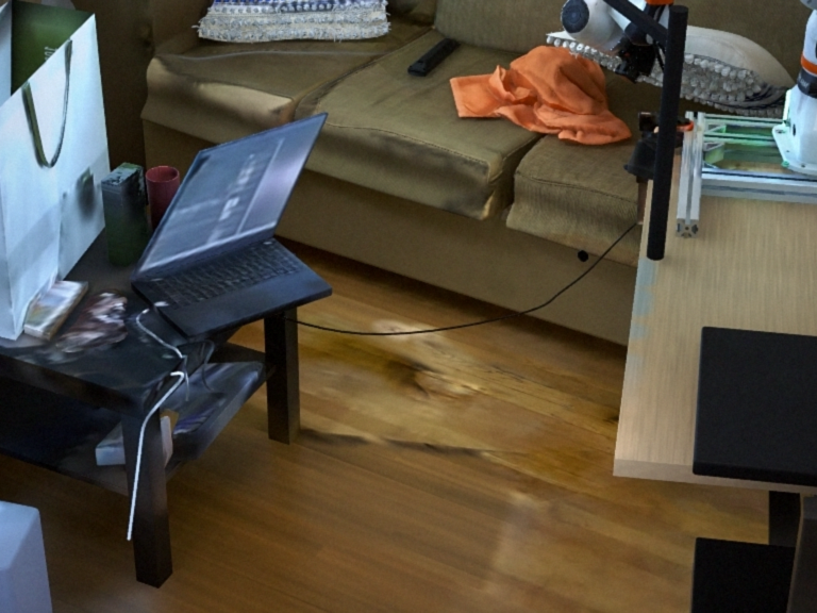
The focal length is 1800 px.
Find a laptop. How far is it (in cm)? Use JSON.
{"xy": [261, 277], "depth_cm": 345.4}
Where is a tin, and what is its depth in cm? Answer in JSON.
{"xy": [130, 196], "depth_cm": 345.2}
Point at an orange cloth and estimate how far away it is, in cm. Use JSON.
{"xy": [572, 109], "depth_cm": 401.6}
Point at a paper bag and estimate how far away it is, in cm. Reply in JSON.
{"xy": [7, 96], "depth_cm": 361.0}
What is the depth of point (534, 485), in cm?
366.3
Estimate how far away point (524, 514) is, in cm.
358.6
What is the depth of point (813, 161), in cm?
320.7
